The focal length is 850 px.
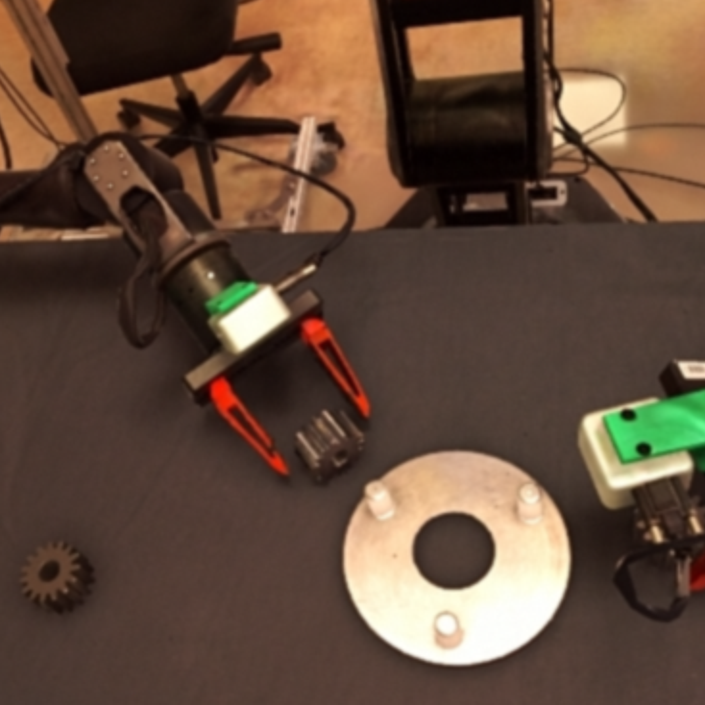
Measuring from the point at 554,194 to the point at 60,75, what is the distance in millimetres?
944

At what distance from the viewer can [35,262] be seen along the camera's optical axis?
77.0cm

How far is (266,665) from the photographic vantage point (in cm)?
51.5

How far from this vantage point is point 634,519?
509 millimetres

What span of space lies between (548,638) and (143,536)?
0.898ft

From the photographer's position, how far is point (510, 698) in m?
0.480

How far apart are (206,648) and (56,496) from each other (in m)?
0.173

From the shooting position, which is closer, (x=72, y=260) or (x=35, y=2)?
(x=72, y=260)

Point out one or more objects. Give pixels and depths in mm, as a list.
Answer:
- silver carrier plate [508,621]: 496 mm

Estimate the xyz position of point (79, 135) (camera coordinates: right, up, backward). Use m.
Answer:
(-0.555, 0.442, -1.703)

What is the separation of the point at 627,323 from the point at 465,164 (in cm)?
41.4

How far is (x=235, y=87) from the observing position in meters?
2.186

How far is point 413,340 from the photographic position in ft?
2.083

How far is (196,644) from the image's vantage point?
53.1 cm

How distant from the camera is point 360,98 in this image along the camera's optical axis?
2.242 metres

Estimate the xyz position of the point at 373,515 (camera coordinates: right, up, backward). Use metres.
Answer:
(0.013, -0.105, -0.549)

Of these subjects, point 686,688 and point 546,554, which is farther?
point 546,554
